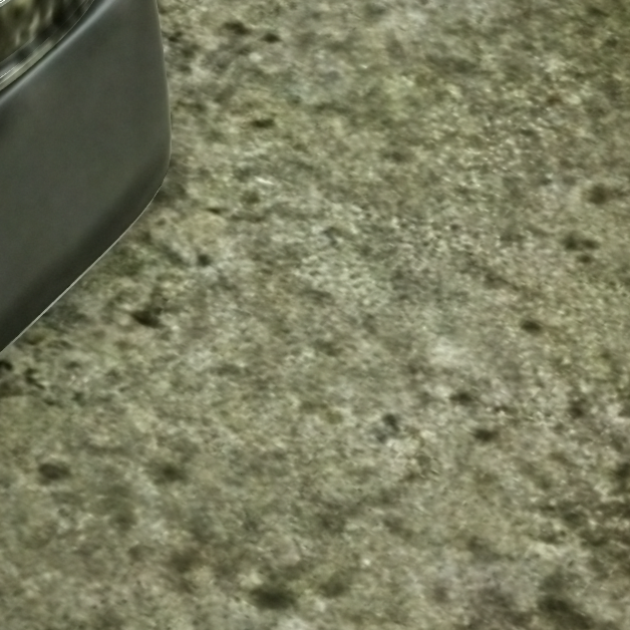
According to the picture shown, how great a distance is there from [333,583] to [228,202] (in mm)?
137

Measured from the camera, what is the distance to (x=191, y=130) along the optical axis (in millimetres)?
1085

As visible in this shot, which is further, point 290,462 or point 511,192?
point 511,192

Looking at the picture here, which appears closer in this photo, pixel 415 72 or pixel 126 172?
pixel 126 172

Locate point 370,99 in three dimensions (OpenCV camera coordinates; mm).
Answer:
(16, -62, 1104)

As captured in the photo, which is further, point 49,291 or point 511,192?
point 511,192

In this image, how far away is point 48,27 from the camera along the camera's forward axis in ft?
3.186

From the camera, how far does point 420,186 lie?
1.083 m

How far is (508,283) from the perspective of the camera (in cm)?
106.1

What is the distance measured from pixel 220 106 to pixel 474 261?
0.291 feet

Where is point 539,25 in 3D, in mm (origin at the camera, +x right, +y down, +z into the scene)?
(66, -86, 1136)

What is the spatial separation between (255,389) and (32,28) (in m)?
0.121

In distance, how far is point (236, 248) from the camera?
3.465 feet

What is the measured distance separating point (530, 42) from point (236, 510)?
208 millimetres

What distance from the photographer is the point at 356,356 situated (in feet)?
3.394

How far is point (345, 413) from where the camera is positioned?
1020 mm

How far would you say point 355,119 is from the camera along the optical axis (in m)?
1.098

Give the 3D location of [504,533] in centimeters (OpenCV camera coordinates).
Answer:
(4.9, 5.7, 99.9)

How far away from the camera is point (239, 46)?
1.112 m

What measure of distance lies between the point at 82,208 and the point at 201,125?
0.274ft
